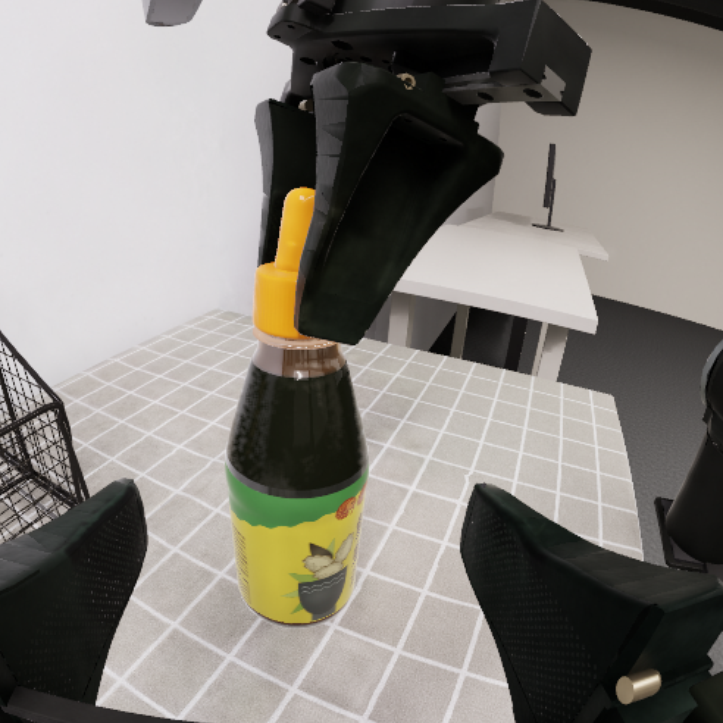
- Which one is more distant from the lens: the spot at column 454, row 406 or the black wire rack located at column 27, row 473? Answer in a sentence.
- The spot at column 454, row 406 is the more distant one.
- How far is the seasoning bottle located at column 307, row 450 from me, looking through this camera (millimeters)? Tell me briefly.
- Looks like 148 millimeters.
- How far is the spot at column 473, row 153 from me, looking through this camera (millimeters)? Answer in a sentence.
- The camera is 115 millimeters from the spot at column 473, row 153.
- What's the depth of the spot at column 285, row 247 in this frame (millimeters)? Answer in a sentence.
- I'd estimate 138 millimeters.
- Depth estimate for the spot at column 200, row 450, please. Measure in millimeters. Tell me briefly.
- Estimated at 377 millimeters.
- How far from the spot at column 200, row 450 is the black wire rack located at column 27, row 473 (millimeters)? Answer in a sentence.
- That's roughly 154 millimeters.
